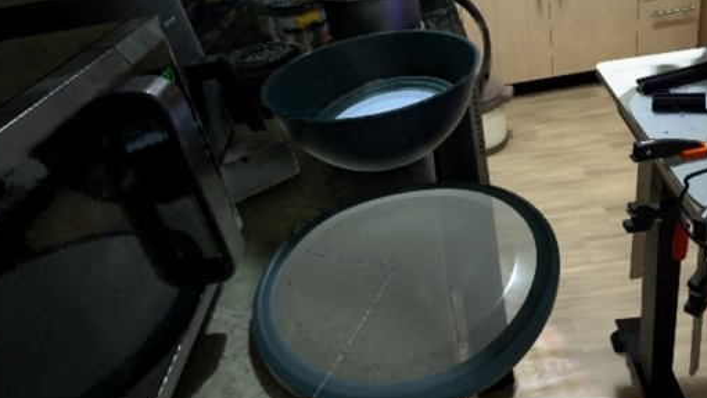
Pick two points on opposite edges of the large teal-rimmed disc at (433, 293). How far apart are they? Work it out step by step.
True size ~ 28.4 cm
Edge pixels: (255, 339), (560, 262)
Size in the image = sqrt((560 - 255)**2 + (339 - 262)**2) = 315 px
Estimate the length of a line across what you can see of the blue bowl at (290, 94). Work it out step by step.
True size ~ 24.5 cm
Edge pixels: (276, 118), (473, 85)
Size in the image = sqrt((473 - 276)**2 + (118 - 85)**2) = 200 px
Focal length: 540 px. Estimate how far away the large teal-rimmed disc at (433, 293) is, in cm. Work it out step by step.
Distance from the camera = focal length * true size / size in the image = 540 * 28.4 / 315 = 48.7 cm
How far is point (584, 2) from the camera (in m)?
2.48
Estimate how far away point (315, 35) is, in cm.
116.4
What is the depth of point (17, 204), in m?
0.30
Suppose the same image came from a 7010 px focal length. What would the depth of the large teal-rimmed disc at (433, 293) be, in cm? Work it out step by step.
Distance from the camera = focal length * true size / size in the image = 7010 * 28.4 / 315 = 632.0 cm
